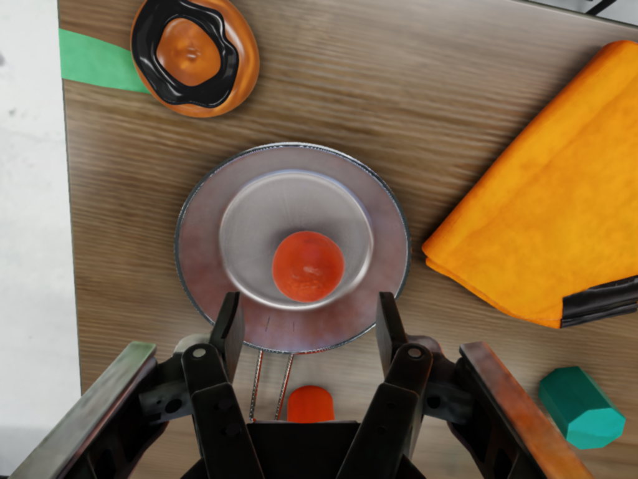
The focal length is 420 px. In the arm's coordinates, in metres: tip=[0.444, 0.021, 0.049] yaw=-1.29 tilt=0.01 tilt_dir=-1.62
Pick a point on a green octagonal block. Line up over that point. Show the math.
Green octagonal block: pixel (597, 423)
Spot straight below the gripper: (311, 257)
Offset right in the image: about 0.190 m
Offset up in the image: about -0.122 m
Image right, in the arm's axes = (cos(yaw), sin(yaw)) = (cos(-1.29), sin(-1.29)) = (0.277, -0.961)
Image up, in the arm's axes = (-sin(yaw), cos(yaw)) = (0.961, 0.277)
Move = offset right * image right + offset up * image up = 0.190 * (0.277, -0.961) + (-0.122) * (0.961, 0.277) = (-0.065, -0.216) m
New position = tip + move = (0.444, 0.021) + (-0.065, -0.216) = (0.379, -0.195) m
Length of the move = sqrt((-0.065)^2 + (-0.216)^2) = 0.226 m
Lined up before the move (within 0.02 m)? 0.226 >= 0.02, so no
